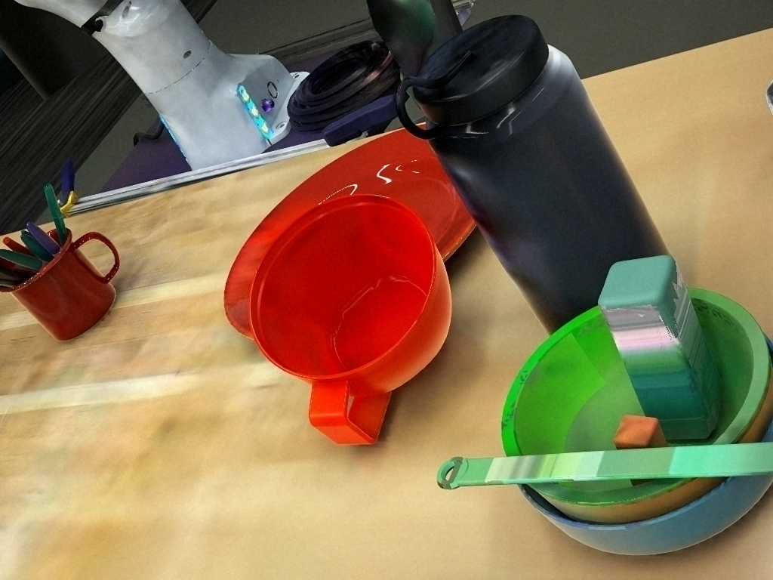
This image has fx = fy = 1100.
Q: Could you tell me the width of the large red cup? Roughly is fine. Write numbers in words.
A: six inches
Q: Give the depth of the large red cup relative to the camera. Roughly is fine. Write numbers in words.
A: thirty-two inches
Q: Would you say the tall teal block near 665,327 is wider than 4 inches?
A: no
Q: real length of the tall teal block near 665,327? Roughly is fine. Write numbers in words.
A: four inches
